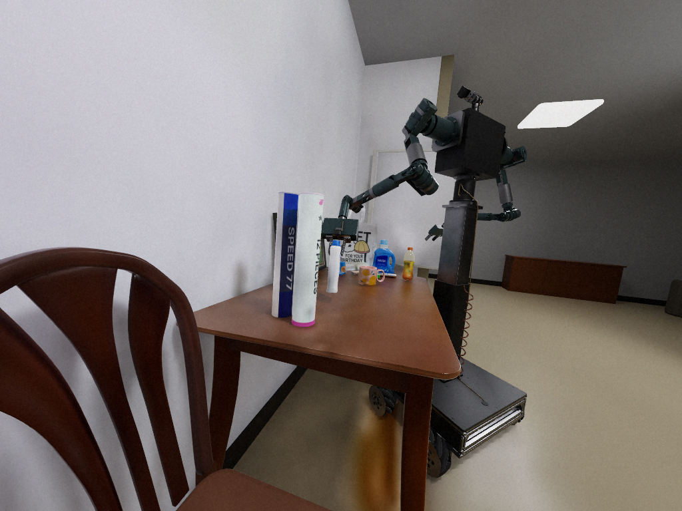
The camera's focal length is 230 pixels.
> Is the white bottle at (336, 256) less than 2 m away from where the picture was taken?
yep
> Out of the spot at pixel (439, 445) and the spot at pixel (485, 388), which is closer in?
spot at pixel (439, 445)
> What's the depth to the pink mug at (369, 273), in meters? Leave out the unit.
1.24
> Work out how far the spot at pixel (481, 421) is from the camera's viewpoint. Give it in meters. Leave out the unit.
1.02
> Is it the spot at pixel (287, 241) or the spot at pixel (441, 385) that's farther from the camera?
spot at pixel (441, 385)
> What's the range from the camera to the spot at pixel (449, 309), in meters? Leave out the unit.
1.24
> How far do you reckon the pink mug at (369, 273) is from the white bottle at (336, 256), in meters? Leave out the unit.
0.40
> Work out how far the spot at pixel (366, 254) is from the camera's viewpoint. Give it in meters. Leave out the unit.
1.68
